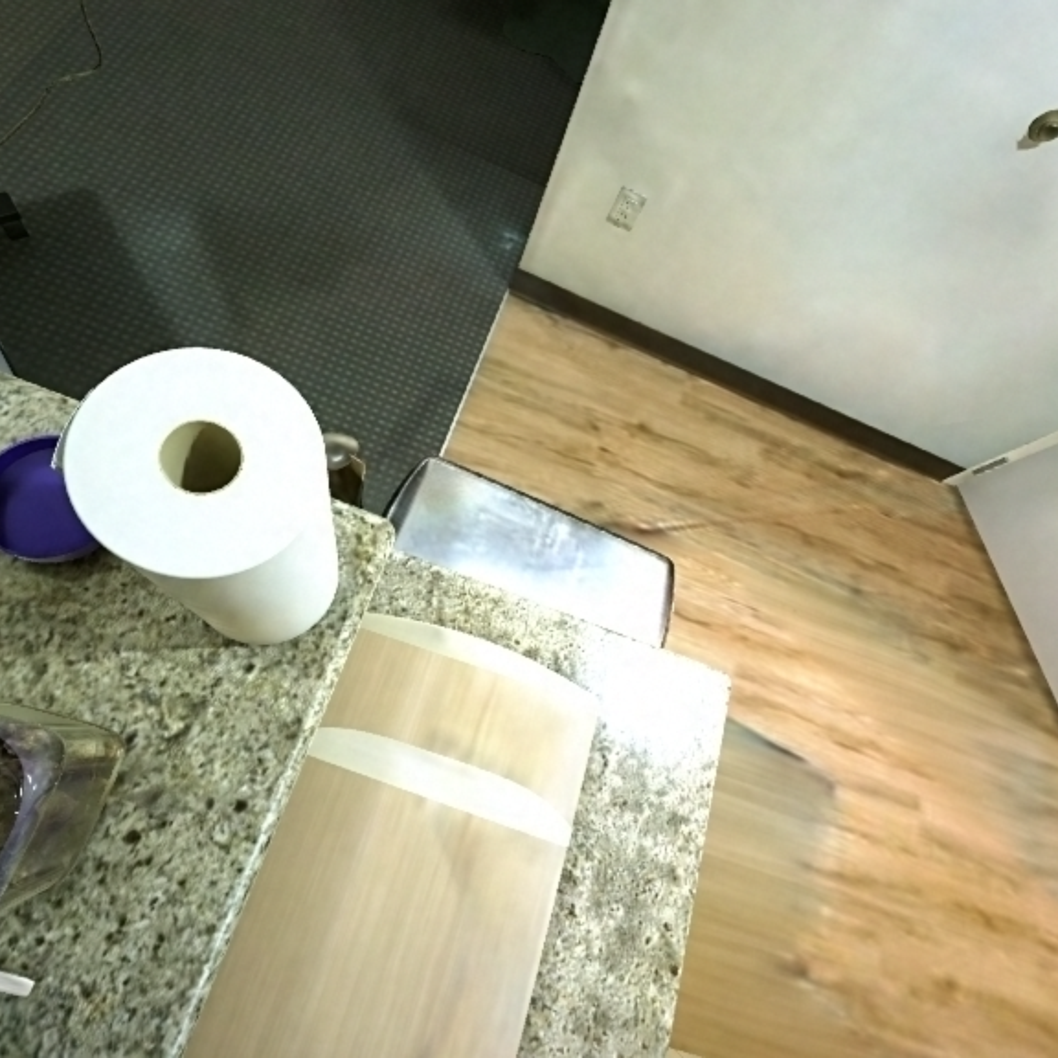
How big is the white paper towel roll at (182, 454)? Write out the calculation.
Physical size: about 20.3 cm
Endpoints: (95, 389), (337, 569)
Size in the image = sqrt((337 - 95)^2 + (569 - 389)^2) = 302 px
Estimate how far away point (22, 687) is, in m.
0.52
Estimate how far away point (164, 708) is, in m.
0.54
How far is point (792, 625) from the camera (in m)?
1.83
